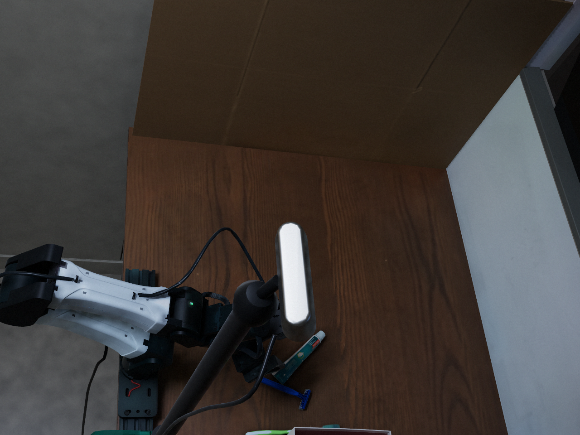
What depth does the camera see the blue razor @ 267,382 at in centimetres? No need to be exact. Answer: About 144cm.
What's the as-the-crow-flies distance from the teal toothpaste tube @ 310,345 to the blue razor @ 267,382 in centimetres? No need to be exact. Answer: About 12cm.
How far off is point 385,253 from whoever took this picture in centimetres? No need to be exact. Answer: About 170cm.
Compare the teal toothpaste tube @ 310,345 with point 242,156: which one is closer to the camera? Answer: The teal toothpaste tube @ 310,345.
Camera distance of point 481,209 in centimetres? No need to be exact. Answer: About 171cm.
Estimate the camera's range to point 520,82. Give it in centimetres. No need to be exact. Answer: About 159cm.
